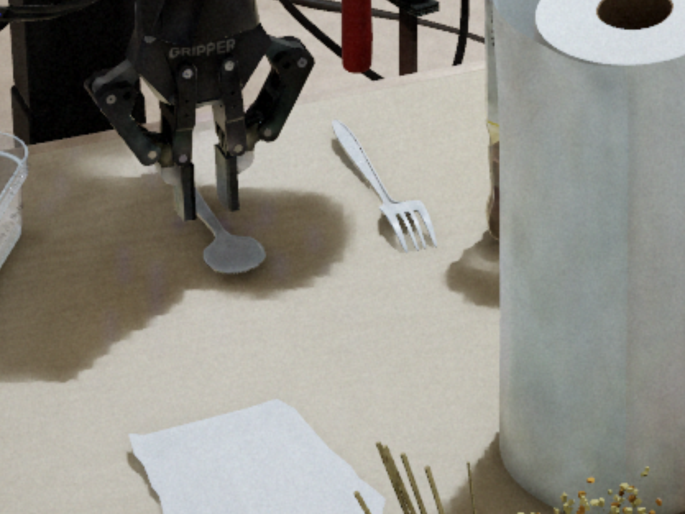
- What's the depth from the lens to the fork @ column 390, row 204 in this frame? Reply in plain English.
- Maybe 9.7 ft.
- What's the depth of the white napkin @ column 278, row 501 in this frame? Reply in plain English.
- Maybe 8.8 ft.
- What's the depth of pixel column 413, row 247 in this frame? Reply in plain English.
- Maybe 9.6 ft.
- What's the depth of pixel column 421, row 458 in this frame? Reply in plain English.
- Maybe 9.0 ft.
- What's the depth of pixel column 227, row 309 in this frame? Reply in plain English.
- Maybe 9.4 ft.
